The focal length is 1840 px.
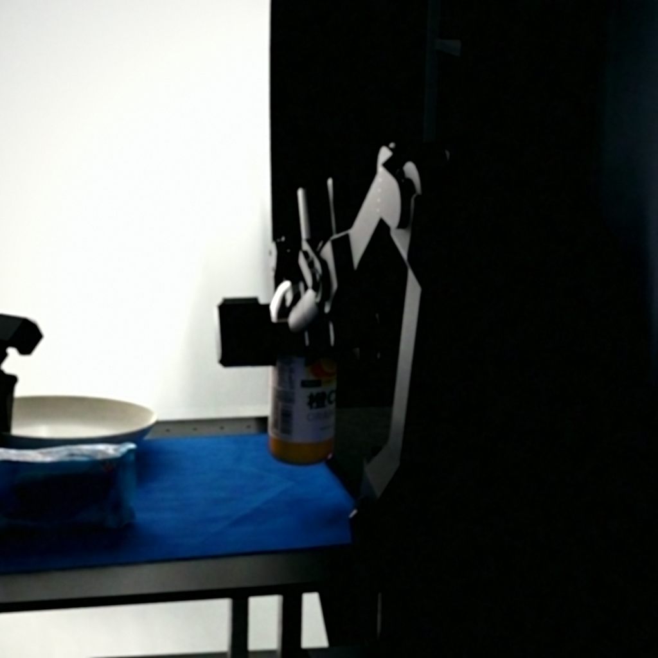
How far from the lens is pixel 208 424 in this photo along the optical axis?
2.040 meters

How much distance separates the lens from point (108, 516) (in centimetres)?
170.4

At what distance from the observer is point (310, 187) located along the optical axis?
1.589 metres

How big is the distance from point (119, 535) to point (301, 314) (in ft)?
0.899

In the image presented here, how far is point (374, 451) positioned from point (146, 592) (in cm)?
28.1

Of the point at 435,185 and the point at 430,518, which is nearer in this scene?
the point at 435,185

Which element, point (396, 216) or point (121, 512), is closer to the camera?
point (396, 216)

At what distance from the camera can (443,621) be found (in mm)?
1377

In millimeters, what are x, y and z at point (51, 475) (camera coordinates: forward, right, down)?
(1675, -253, 133)

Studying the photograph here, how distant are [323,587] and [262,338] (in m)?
0.230

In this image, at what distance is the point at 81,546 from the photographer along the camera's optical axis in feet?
5.449

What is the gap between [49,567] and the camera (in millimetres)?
1611

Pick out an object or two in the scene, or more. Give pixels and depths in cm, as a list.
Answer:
- blue packet (91,483): 168.7 cm

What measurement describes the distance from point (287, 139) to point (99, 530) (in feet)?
2.025

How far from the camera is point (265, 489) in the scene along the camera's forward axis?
71.85 inches

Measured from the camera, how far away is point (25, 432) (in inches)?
76.00

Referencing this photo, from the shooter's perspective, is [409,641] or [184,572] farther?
[184,572]

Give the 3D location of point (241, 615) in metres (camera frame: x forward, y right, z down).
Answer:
(1.952, -0.093, 0.304)
